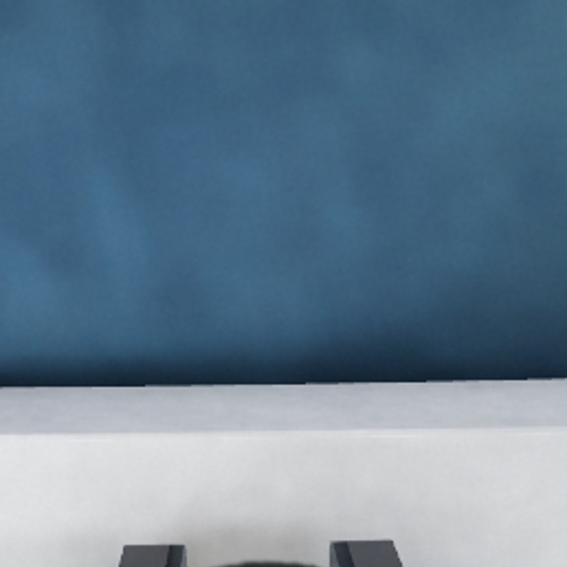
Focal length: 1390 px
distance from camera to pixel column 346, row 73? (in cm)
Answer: Approx. 17.8cm.
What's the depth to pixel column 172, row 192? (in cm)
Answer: Approx. 18.0cm.
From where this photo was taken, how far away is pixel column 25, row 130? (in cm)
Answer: Approx. 17.7cm.
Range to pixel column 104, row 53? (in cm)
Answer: Approx. 17.6cm.
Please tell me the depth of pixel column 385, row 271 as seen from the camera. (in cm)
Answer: Approx. 18.3cm.
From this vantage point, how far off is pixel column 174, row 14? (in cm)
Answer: Approx. 17.6cm.
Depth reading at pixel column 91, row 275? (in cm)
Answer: Approx. 18.1cm.
